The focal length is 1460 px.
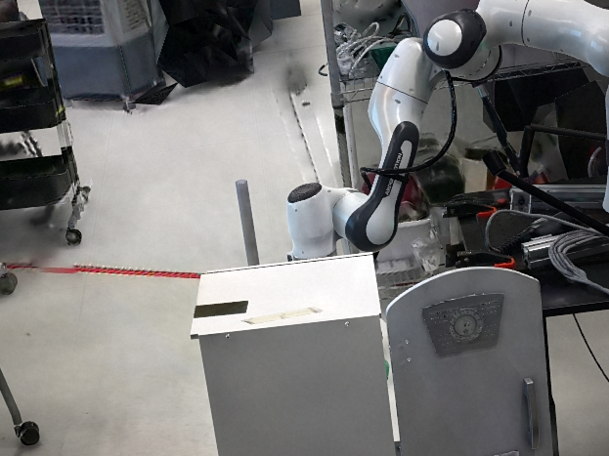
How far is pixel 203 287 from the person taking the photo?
2493 mm

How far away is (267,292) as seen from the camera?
2441 millimetres

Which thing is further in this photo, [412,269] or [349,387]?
[412,269]

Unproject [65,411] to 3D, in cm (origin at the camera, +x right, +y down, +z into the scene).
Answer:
(-63.8, 49.2, 389.6)

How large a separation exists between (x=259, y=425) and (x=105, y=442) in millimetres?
1426

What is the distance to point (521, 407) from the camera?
2.406 m

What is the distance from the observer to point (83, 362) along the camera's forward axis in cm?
415.1

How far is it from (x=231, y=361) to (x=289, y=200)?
568 mm

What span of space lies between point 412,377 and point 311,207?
0.557 meters

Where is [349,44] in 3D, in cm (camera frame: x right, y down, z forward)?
(12.0, -49.0, 388.9)

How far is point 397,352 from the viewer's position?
2.330 metres

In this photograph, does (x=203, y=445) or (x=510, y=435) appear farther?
(x=203, y=445)

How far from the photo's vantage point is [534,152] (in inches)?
168.61

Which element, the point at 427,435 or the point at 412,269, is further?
the point at 412,269

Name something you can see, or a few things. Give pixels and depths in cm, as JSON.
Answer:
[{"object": "toy fridge door", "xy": [461, 325], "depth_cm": 233.0}]

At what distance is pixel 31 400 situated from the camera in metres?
3.978

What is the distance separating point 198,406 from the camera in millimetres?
3829

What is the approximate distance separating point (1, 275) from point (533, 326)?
2661mm
